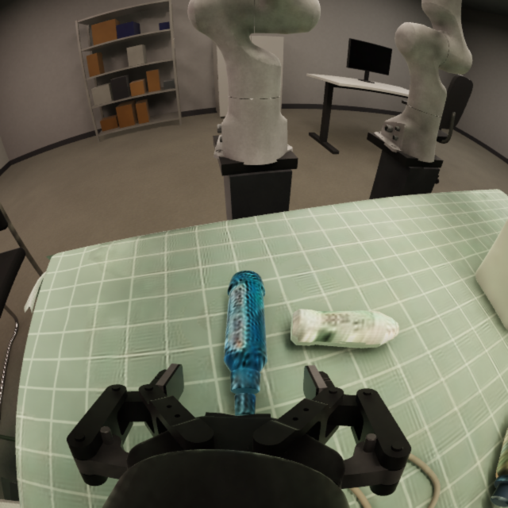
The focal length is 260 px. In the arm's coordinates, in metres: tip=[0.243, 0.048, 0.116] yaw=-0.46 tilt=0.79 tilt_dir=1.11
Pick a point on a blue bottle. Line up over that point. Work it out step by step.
Blue bottle: at (241, 350)
Where the gripper would land: (246, 399)
Error right in the image ≈ -0.003 m
Error up in the image ≈ 0.034 m
Image right, in the arm's axes = (cos(yaw), sin(yaw)) = (cos(-0.46), sin(-0.46)) = (0.896, -0.444)
Image up, in the arm's axes = (-sin(yaw), cos(yaw)) = (0.444, 0.896)
Move = error right × image right + error up × image up = -0.003 × (0.896, -0.444) + 0.034 × (0.444, 0.896) = (0.012, 0.032) m
Goal = tip + move = (0.243, 0.048) + (0.012, 0.032) = (0.255, 0.080) m
Length of the move = √(0.012² + 0.032²) = 0.034 m
Already lined up (within 0.02 m)? 0.034 ≥ 0.02, so no
